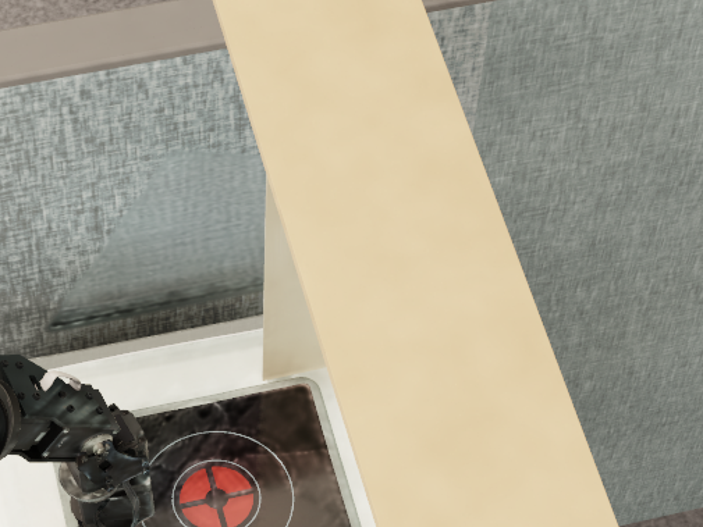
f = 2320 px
(1) What is the distance between the camera and pixel column 441, row 369?
Solution: Pixel column 441, row 369 sits 117 centimetres from the camera.
(2) How far does the camera sit from pixel column 294, row 27?
Solution: Pixel column 294, row 27 sits 129 centimetres from the camera.
(3) Estimate depth: pixel column 244, row 20.
Solution: Pixel column 244, row 20 sits 129 centimetres from the camera.
